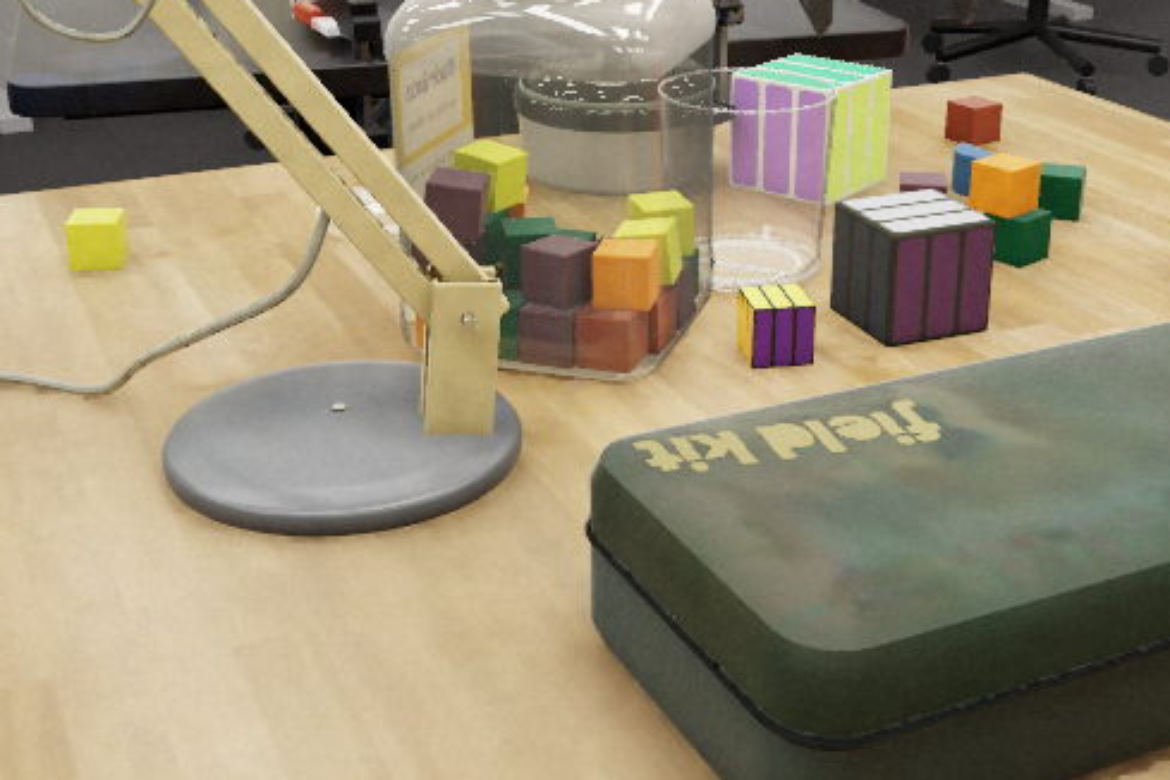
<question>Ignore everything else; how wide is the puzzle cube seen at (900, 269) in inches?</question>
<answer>Approximately 3.0 inches.</answer>
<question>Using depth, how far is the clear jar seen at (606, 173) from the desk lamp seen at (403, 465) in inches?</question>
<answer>Approximately 6.0 inches.</answer>
